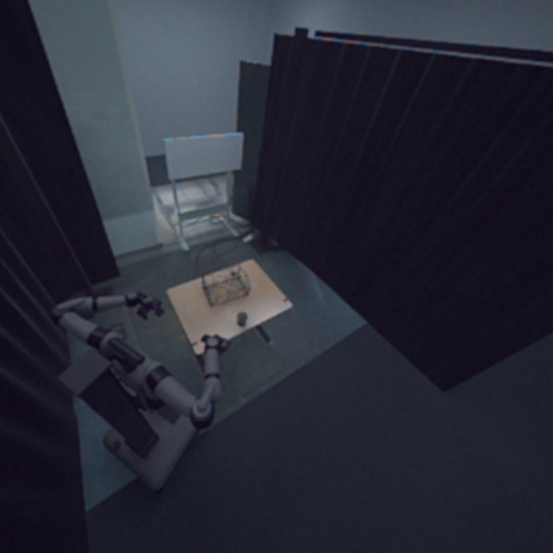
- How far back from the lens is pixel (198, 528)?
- Roughly 1.47 m from the viewpoint.
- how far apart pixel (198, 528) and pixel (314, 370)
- Around 1.26 m.
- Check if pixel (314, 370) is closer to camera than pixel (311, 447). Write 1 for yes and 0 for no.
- 0
